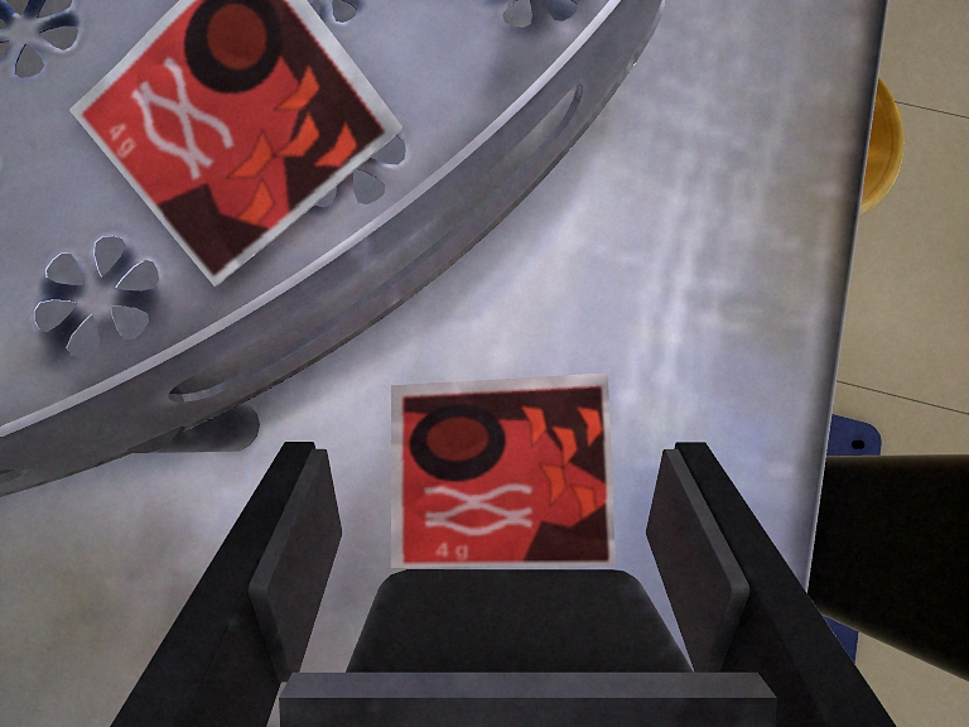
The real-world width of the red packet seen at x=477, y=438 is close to 0.059 meters.
